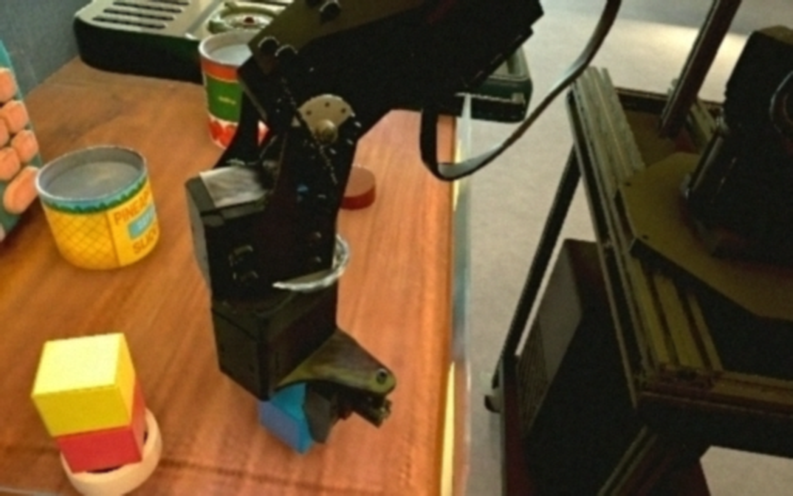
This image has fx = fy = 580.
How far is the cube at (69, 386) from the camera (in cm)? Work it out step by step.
Actual size ≈ 4.1 cm
Opposite edges: (32, 391), (134, 378)
Size in the image = √((134 - 32)² + (391 - 378)²) = 103 px
Depth = focal length × actual size / size in the image = 580 × 4.1 / 103 = 23.1 cm
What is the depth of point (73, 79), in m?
0.569
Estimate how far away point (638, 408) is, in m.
0.384
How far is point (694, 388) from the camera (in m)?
0.371
